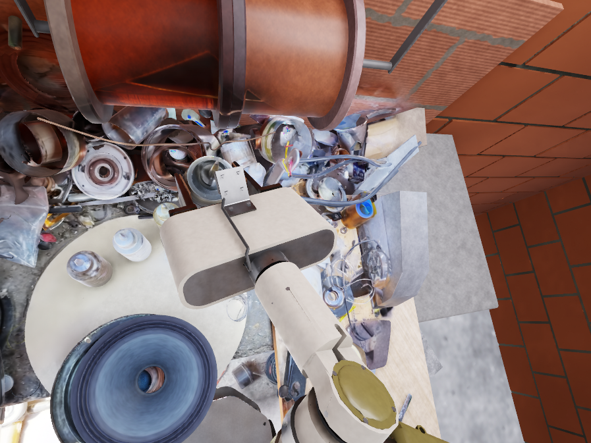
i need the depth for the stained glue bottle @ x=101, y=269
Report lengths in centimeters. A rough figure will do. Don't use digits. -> Fifty-two centimetres.
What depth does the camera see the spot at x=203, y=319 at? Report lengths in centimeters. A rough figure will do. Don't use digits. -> Sixty-two centimetres.
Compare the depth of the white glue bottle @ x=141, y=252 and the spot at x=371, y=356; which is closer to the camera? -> The white glue bottle @ x=141, y=252.
